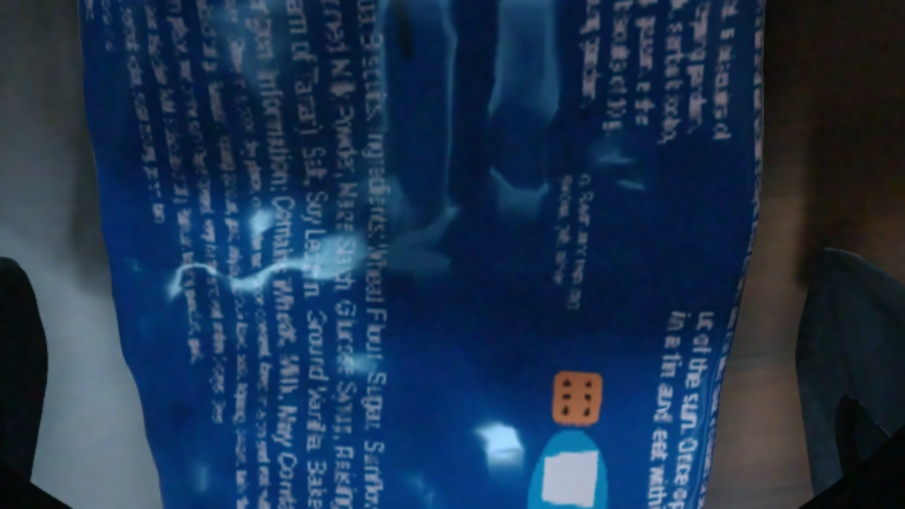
**Question:** What distance is the spot at pixel column 57, row 296 from the robot's fingertips?
**Answer:** 1.6 inches.

**Question:** How far do I need to slide sideways to line up with the spot at pixel column 45, row 37?
**Answer:** Left by 1.4 inches.

**Question:** Right or left: which way to slide the gripper toward the spot at pixel column 872, row 34?
**Answer:** Right.

